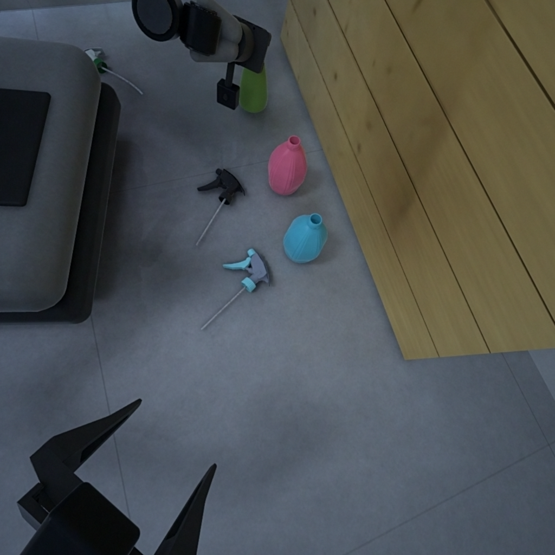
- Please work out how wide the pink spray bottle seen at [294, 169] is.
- 3.4 in
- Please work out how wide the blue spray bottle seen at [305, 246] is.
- 3.0 in
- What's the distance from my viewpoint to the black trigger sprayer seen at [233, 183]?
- 26.7 in
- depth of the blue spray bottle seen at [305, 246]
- 22.7 in
